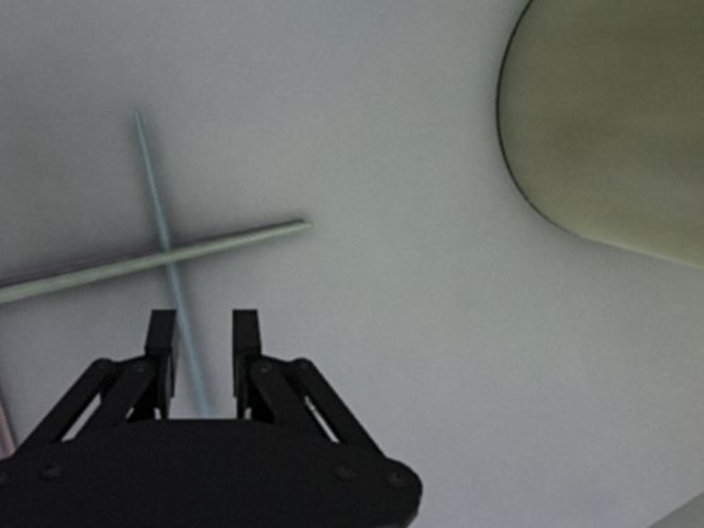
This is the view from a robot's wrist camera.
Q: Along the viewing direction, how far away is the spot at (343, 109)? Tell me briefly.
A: 28.4 centimeters or so.
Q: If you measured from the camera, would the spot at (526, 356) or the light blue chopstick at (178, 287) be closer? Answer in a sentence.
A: The light blue chopstick at (178, 287) is nearer the lens.
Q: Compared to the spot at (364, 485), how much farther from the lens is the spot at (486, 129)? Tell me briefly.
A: Estimated 19.3 centimeters.
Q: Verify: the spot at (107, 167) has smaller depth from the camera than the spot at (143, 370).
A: No
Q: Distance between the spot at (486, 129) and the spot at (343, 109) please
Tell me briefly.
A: roughly 7.7 centimeters
